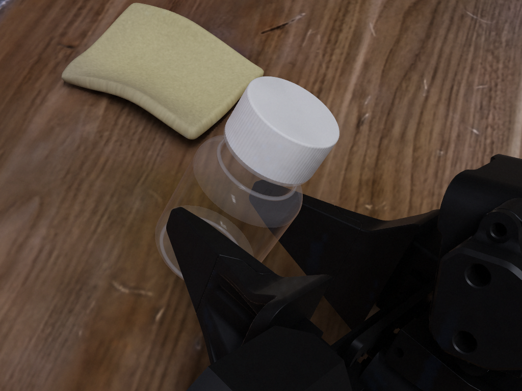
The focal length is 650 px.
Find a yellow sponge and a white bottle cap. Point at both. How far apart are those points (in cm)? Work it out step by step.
Yellow sponge: at (162, 56), depth ≈ 41.8 cm
White bottle cap: at (299, 142), depth ≈ 21.6 cm
Difference in the image plane ≈ 10.4 cm
Depth difference = 41.8 - 21.6 = 20.2 cm
Straight-line distance = sqrt(difference in the image plane^2 + depth difference^2) = sqrt(10.4^2 + 20.2^2) = 22.7 cm
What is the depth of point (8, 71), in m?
0.418
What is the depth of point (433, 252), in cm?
24.8
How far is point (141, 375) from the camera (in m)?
0.308
